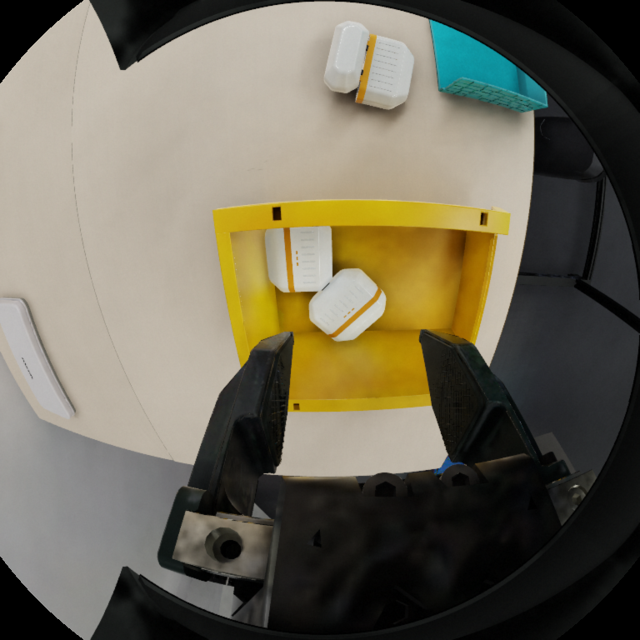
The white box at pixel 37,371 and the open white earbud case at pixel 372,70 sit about 0.518 m from each other.
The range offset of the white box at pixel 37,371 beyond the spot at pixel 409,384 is 0.082 m.
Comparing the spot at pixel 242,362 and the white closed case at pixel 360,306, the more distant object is the white closed case at pixel 360,306.
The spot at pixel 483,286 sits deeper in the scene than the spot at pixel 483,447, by 0.097 m.
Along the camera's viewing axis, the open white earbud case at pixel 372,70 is 0.114 m out.
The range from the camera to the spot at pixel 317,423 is 0.280 m.
